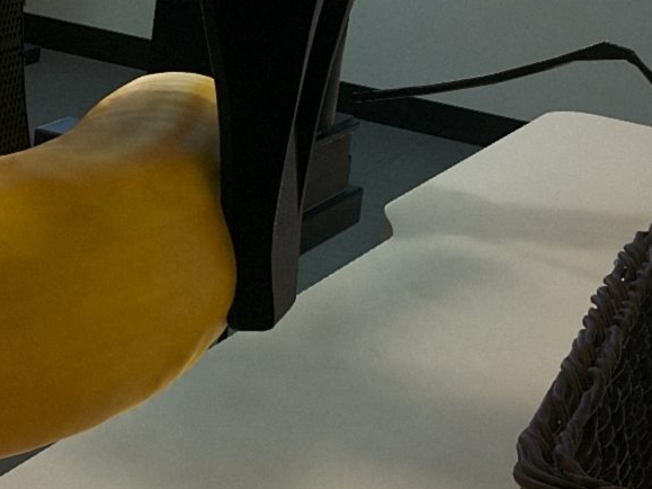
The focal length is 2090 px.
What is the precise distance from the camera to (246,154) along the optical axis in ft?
0.993

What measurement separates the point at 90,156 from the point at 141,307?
0.024m

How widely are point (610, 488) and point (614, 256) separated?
54.8cm

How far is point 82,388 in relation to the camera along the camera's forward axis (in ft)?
0.890

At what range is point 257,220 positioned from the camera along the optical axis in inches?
12.03

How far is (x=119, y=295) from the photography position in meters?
0.275

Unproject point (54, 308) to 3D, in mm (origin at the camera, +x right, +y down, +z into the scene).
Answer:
(-34, 8, 265)

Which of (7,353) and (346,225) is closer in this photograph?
(7,353)

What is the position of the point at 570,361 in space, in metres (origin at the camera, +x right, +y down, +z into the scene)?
(0.074, 0.035, 0.636)

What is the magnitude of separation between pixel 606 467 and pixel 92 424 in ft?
1.209

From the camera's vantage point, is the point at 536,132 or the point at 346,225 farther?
the point at 536,132

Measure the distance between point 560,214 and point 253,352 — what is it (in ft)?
1.009

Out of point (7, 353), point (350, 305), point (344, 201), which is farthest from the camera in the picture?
point (344, 201)

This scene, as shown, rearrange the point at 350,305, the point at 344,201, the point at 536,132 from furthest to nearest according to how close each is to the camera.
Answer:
the point at 536,132, the point at 344,201, the point at 350,305

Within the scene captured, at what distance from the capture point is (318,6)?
0.296 m

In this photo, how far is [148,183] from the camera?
0.943 ft

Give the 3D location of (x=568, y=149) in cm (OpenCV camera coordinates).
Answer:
(14.8, -5.8, 128.5)

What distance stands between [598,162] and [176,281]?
0.994 m

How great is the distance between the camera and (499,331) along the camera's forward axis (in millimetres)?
952

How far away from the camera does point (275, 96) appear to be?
0.299 meters

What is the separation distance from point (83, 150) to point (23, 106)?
0.049m

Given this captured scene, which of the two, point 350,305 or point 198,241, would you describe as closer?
point 198,241

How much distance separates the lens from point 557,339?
3.123 ft
